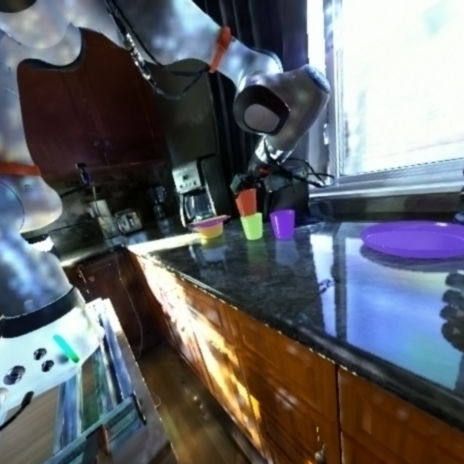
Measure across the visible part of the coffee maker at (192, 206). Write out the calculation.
Actual size ~ 15.4 cm
Opposite edges: (181, 210), (210, 202)
Size in the image = sqrt((210 - 181)**2 + (210 - 202)**2) = 30 px
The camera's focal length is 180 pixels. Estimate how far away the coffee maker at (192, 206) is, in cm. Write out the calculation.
Distance = focal length * actual size / size in the image = 180 * 15.4 / 30 = 92.4 cm
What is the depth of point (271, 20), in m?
0.654
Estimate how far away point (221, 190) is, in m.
0.968
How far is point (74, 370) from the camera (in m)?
0.361
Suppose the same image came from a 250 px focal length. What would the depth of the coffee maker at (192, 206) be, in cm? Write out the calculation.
Distance = focal length * actual size / size in the image = 250 * 15.4 / 30 = 128.3 cm
